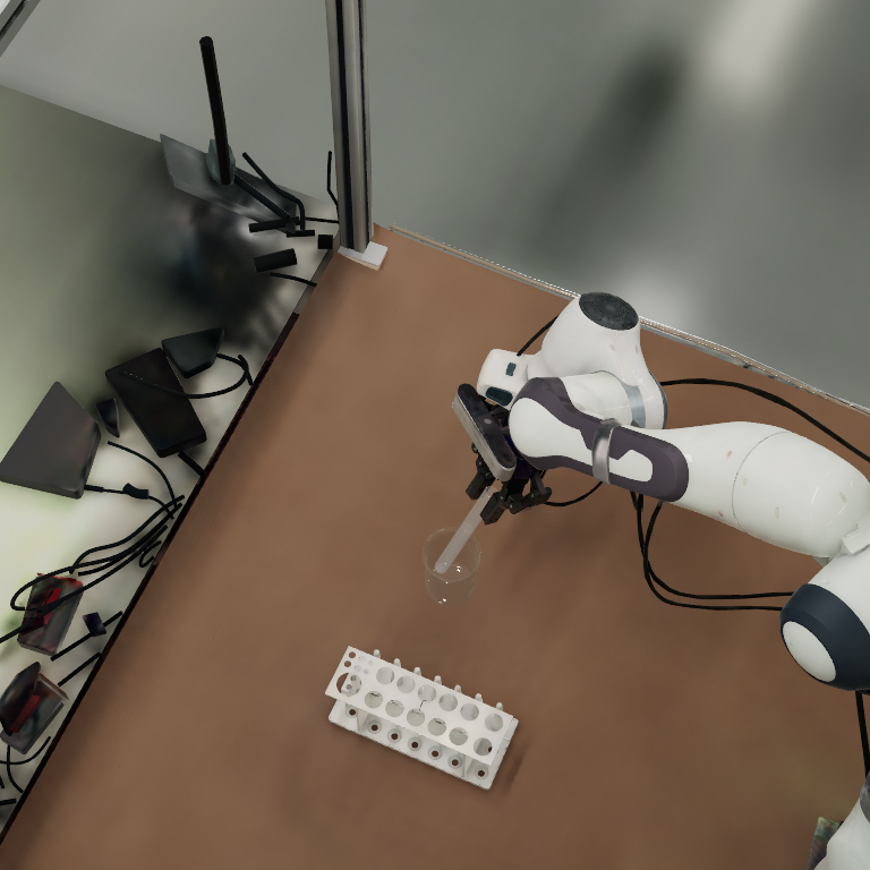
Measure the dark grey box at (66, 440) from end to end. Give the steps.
Actual span ≈ 13.2 cm
Edges: (34, 489), (86, 411)
Apparent span = √((86 - 34)² + (489 - 411)²) = 94 px
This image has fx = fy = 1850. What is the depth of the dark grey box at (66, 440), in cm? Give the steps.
Distance = focal length · actual span / apparent span = 1850 · 13.2 / 94 = 259.8 cm
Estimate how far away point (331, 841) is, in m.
2.315
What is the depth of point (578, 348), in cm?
203.9
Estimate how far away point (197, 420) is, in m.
2.577
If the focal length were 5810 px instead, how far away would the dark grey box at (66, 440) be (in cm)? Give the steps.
Distance = focal length · actual span / apparent span = 5810 · 13.2 / 94 = 815.9 cm
